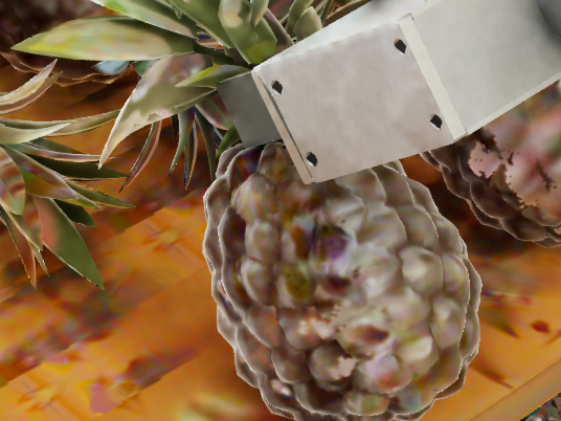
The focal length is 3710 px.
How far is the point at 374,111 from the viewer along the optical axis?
47.40 inches

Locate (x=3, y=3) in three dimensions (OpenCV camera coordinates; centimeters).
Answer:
(-11.0, -8.2, 148.0)

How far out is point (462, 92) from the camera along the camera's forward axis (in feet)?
3.894

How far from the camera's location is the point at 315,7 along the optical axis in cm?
137.8

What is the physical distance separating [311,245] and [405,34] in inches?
6.55

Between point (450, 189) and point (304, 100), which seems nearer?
point (304, 100)

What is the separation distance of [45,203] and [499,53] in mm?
287

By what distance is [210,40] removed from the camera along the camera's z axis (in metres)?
1.495

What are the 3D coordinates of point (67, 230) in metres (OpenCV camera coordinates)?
(-0.082, 0.008, 1.430)

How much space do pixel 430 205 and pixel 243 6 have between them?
0.344 ft

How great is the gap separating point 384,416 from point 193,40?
201 mm

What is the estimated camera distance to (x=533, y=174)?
1436 millimetres

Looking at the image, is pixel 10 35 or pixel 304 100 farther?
pixel 10 35

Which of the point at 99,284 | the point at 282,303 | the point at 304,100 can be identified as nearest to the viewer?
the point at 304,100

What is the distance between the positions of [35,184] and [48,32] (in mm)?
107

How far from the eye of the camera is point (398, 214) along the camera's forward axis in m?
1.349

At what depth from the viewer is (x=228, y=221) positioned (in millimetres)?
1336

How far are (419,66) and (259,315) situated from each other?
0.616 feet

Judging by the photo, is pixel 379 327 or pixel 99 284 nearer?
pixel 379 327

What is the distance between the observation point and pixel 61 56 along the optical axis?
4.308 ft

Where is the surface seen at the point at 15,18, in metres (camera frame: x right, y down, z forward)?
(-0.106, -0.077, 1.480)

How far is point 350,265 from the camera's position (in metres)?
1.331

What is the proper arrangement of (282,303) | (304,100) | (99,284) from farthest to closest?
(99,284) → (282,303) → (304,100)
